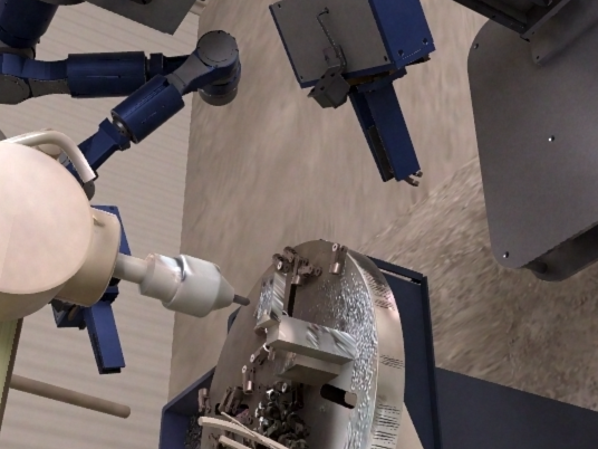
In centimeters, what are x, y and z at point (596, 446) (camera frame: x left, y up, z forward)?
(-53.0, -39.5, 160.4)

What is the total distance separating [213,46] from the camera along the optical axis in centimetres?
128.2

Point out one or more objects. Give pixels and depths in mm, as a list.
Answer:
- drill chuck [176,285]: 780 mm
- metal drilling jig [311,357]: 871 mm

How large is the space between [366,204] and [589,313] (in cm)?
99.0

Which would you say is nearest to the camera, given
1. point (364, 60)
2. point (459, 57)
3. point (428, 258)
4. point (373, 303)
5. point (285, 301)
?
point (364, 60)

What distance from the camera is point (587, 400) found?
1.729 m

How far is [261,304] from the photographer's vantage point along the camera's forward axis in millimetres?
851

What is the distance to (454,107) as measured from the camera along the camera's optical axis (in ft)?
7.932

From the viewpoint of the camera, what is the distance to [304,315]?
980mm

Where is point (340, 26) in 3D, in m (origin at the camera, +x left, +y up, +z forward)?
(-0.035, 0.166, 0.750)

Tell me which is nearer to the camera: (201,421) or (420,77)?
(201,421)

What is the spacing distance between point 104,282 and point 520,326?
1.386 m

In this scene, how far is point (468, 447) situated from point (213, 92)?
2.275 ft

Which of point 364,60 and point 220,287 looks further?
point 220,287

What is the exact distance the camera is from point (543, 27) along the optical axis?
5.169ft

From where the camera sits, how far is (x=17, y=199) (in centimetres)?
60.5

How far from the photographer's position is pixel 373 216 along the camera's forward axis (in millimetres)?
2622

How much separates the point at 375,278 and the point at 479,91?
908 millimetres
